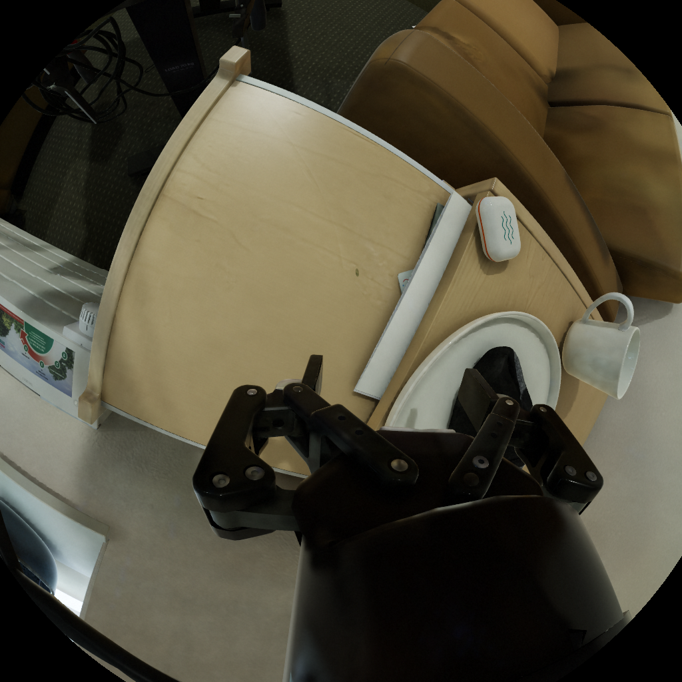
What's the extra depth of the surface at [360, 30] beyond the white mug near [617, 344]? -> I'd say 45.1cm.
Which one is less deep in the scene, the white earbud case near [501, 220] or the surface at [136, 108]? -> The closer one is the white earbud case near [501, 220].
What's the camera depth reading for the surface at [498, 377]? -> Close to 20.5cm.
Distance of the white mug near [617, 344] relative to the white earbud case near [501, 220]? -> Around 20.3cm.
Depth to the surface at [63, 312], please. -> Depth: 28.7cm.
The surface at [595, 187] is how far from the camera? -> About 38.5cm.
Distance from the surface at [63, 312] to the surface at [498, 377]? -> Somewhere around 59.0cm.
